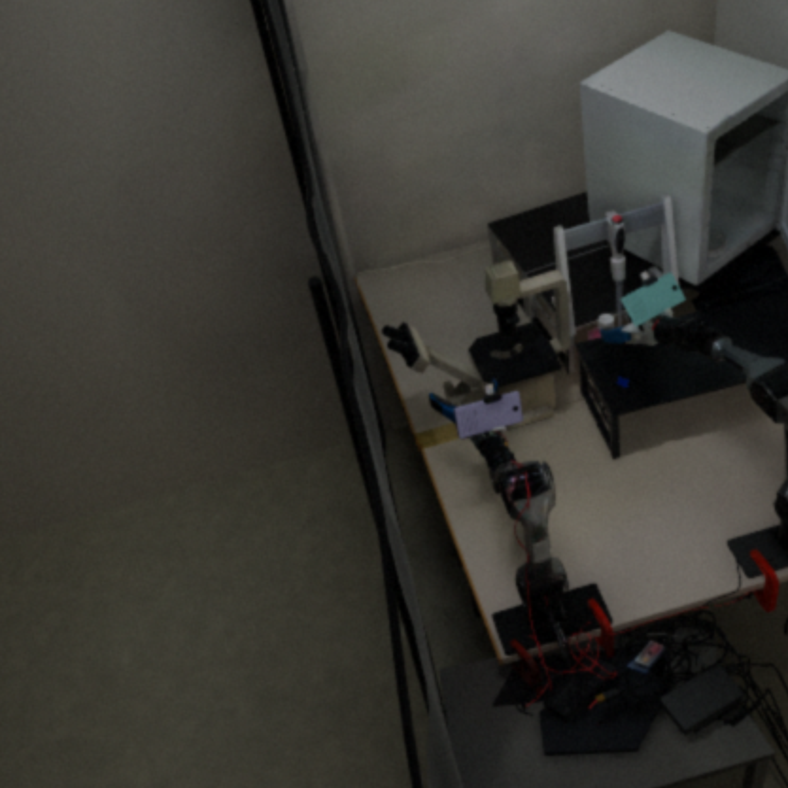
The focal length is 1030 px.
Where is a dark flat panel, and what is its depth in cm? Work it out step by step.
Pixel: (624, 734)
Endpoints: (542, 742), (657, 713)
Apparent span = √((657 − 542)² + (742 − 713)²) = 119 px
True span ≈ 23.9 cm
Distance = focal length × true span ÷ apparent span = 1030 × 23.9 ÷ 119 = 206.9 cm
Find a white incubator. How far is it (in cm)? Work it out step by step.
Pixel: (694, 104)
Endpoints: (687, 286), (734, 52)
Apparent span = √((734 − 687)² + (286 − 52)²) = 239 px
True span ≈ 56.9 cm
Distance = focal length × true span ÷ apparent span = 1030 × 56.9 ÷ 239 = 245.2 cm
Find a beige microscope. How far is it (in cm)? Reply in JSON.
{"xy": [486, 363], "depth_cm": 252.4}
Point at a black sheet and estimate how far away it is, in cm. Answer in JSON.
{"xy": [753, 276], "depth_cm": 260.9}
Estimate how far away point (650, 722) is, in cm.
207.2
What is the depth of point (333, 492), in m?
3.511
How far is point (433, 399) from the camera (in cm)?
240.7
